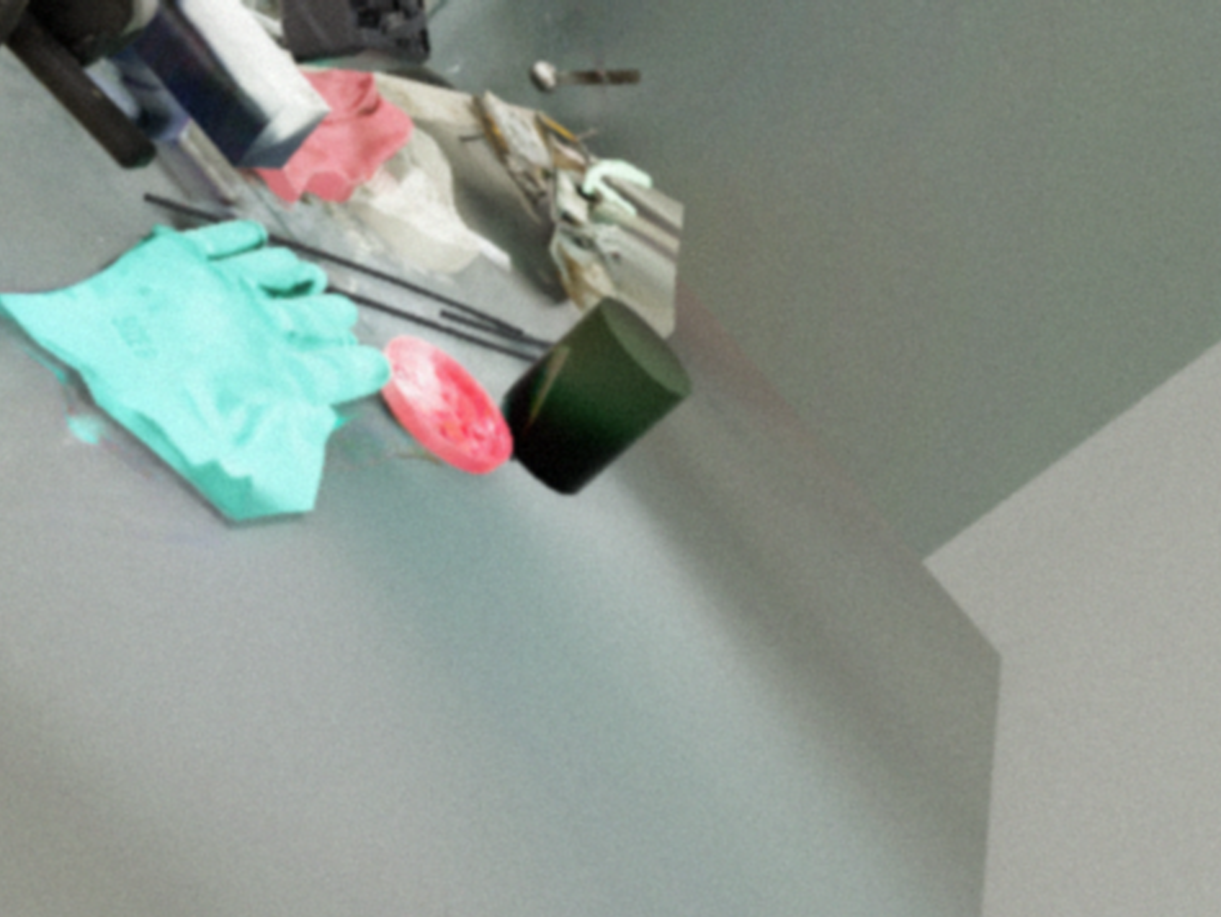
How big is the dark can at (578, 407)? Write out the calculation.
Real size ≈ 13.7 cm
Edge pixels: (518, 462), (659, 335)
Size in the image = sqrt((659 - 518)^2 + (462 - 335)^2) = 190 px
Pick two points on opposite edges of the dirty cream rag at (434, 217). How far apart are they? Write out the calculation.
Real size ≈ 10.5 cm
Edge pixels: (380, 165), (476, 257)
Size in the image = sqrt((476 - 380)^2 + (257 - 165)^2) = 133 px
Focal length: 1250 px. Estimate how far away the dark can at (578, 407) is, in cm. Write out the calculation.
Distance = focal length * real size / size in the image = 1250 * 13.7 / 190 = 90.1 cm
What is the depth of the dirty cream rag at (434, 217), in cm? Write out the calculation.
Distance = focal length * real size / size in the image = 1250 * 10.5 / 133 = 98.7 cm
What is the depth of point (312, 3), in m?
0.431
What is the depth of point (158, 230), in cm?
68.0
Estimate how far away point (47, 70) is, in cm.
47.8
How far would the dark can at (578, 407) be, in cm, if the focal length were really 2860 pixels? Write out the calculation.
Distance = focal length * real size / size in the image = 2860 * 13.7 / 190 = 206.2 cm
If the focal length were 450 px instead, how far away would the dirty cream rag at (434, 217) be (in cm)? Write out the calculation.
Distance = focal length * real size / size in the image = 450 * 10.5 / 133 = 35.5 cm
